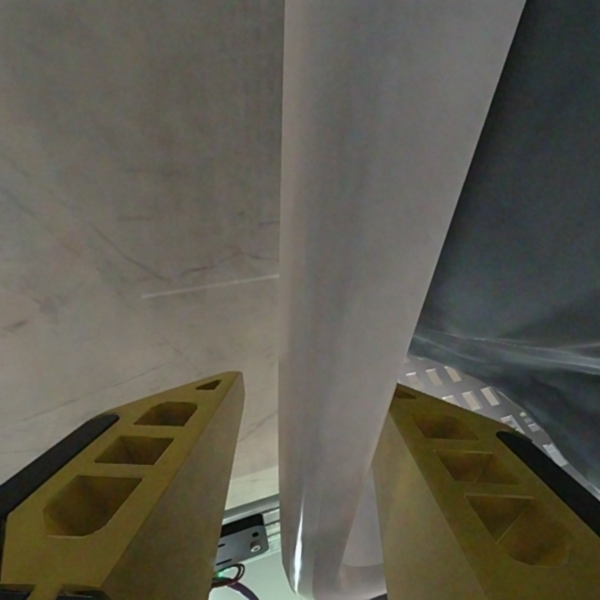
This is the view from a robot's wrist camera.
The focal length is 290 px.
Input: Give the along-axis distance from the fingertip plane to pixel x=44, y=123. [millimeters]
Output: About 36 millimeters.
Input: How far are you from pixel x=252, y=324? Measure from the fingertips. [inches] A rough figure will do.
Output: Around 3 inches, I'd say.
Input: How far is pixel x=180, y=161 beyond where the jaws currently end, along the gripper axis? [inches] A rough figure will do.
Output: That'd be 2 inches.
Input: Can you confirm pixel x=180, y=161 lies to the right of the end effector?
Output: No
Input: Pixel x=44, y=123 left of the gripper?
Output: Yes
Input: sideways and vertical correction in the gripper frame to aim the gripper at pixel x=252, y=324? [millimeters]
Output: To line the gripper up with pixel x=252, y=324 in its own frame, it should move 29 millimeters to the left and 19 millimeters down.
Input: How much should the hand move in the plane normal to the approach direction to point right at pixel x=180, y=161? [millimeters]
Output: Move 47 millimeters to the left and 60 millimeters up.
